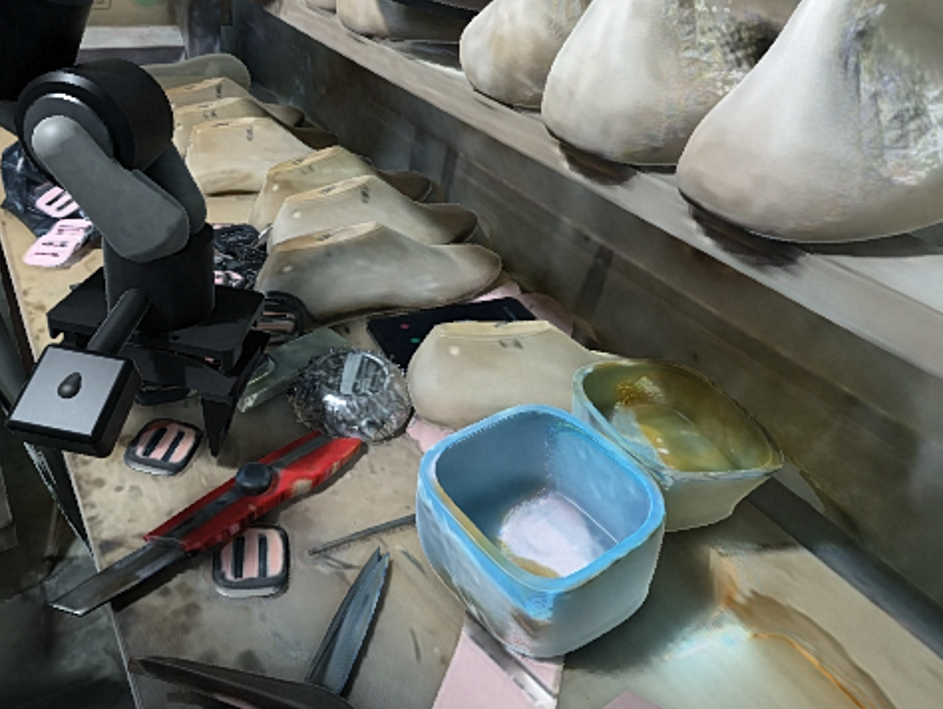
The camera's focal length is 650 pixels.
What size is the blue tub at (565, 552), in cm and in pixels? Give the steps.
Real span ≈ 13.2 cm
Edge pixels: (450, 434), (631, 615)
Span in the image = √((631 - 450)² + (615 - 434)²) = 256 px
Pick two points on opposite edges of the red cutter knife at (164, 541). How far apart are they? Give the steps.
Real span ≈ 18.2 cm
Edge pixels: (52, 607), (345, 438)
Span in the image = √((345 - 52)² + (607 - 438)²) = 338 px
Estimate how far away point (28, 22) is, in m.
0.28
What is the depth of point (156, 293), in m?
0.33
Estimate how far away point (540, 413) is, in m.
0.38
